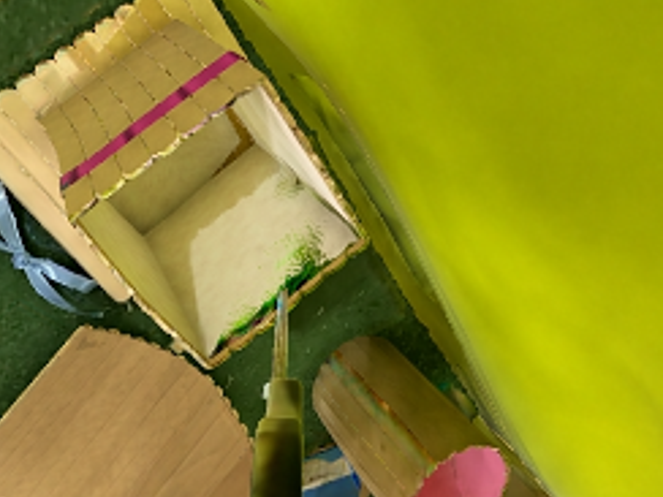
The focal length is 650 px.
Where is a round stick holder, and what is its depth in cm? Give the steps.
Position in the image: (406, 446)
Edges: (364, 483), (448, 399)
Span in the image = √((448 - 364)² + (483 - 399)²) = 119 px
Actual span ≈ 6.3 cm
Depth = focal length · actual span / span in the image = 650 · 6.3 / 119 = 34.4 cm
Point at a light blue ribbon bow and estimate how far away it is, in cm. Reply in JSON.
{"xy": [44, 267], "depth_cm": 31.3}
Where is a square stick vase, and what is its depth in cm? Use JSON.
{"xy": [188, 213], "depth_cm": 31.9}
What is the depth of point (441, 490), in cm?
37.0
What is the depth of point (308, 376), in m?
0.406
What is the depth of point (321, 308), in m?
0.394
